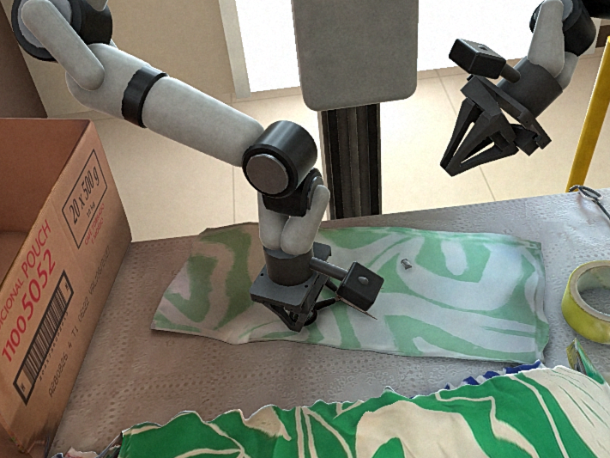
the black cable at (x=606, y=212) range from camera (meters) ... 0.987
the surface at (x=427, y=237) depth estimate (meters) ... 0.985
distance camera to the surface at (x=172, y=436) (meters) ... 0.649
the surface at (x=449, y=216) depth value (meters) ... 1.019
